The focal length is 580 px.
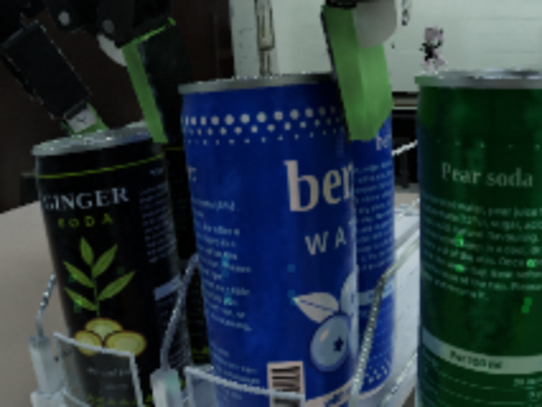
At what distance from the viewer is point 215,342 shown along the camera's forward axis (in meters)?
0.19

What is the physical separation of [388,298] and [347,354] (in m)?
0.05

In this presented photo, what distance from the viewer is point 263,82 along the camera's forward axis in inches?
6.13

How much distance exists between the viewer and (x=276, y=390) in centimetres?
17.7

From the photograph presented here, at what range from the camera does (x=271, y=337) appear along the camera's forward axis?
0.17 meters

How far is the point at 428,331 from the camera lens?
16.4 cm

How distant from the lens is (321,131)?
0.16m

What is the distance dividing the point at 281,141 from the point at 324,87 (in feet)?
0.07

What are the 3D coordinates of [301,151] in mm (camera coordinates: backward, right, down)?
(-161, 8, -14)

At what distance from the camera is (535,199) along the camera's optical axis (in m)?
0.13

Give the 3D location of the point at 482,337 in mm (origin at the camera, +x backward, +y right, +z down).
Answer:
(-147, 57, 34)

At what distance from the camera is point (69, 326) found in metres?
0.22

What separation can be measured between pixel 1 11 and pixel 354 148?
264 mm

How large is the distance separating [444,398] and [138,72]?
0.14 m
